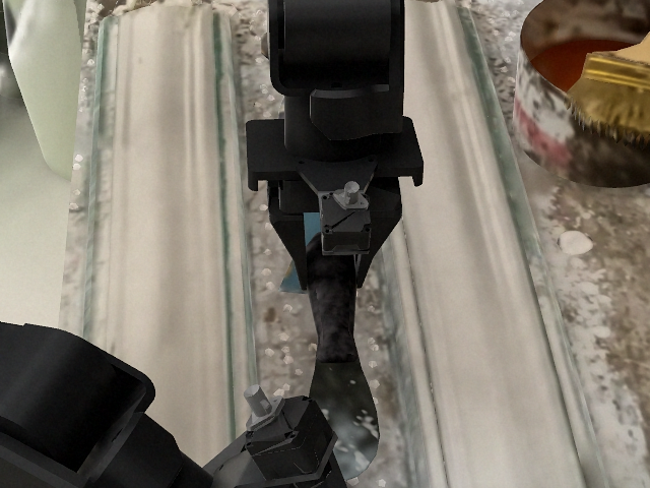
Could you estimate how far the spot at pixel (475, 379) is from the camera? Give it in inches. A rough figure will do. approximately 32in
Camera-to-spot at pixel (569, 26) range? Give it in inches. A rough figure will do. approximately 41in
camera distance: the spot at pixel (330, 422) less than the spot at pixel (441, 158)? yes
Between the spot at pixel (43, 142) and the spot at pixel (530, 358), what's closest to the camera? the spot at pixel (530, 358)
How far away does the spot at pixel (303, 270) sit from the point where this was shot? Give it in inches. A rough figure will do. approximately 31in
